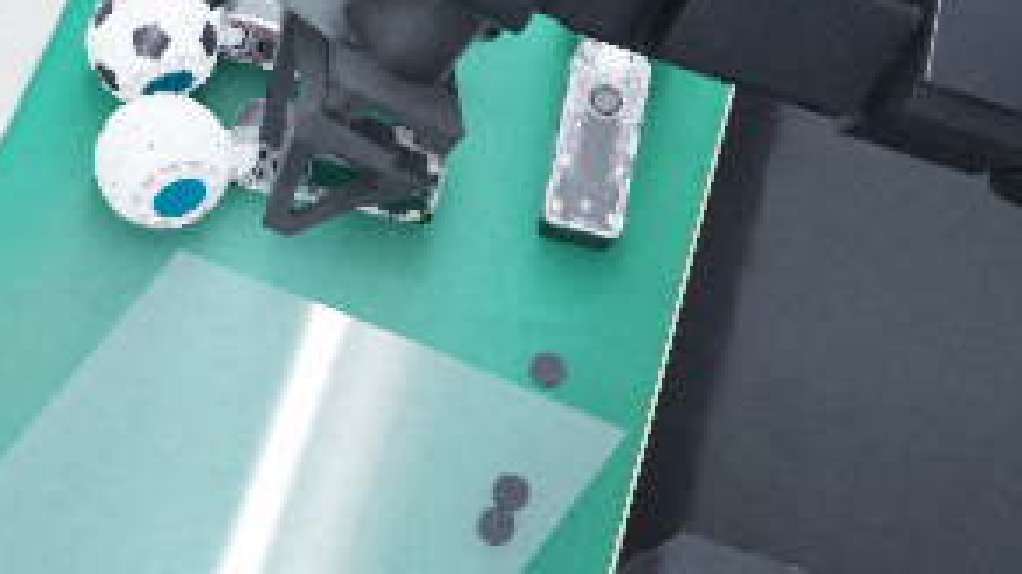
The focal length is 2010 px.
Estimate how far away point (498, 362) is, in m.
0.999
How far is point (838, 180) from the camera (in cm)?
198.8
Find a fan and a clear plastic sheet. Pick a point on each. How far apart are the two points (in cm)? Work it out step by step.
Fan: at (176, 176), depth ~ 96.0 cm
Clear plastic sheet: at (236, 554), depth ~ 92.6 cm
Gap in the image plane ~ 17.5 cm
Depth gap = 96.0 - 92.6 = 3.4 cm
Total distance = sqrt(gap in the image plane**2 + depth gap**2) = sqrt(17.5**2 + 3.4**2) = 17.8 cm
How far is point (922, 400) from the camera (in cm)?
188.1
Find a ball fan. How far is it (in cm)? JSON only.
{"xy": [596, 148], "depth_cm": 103.6}
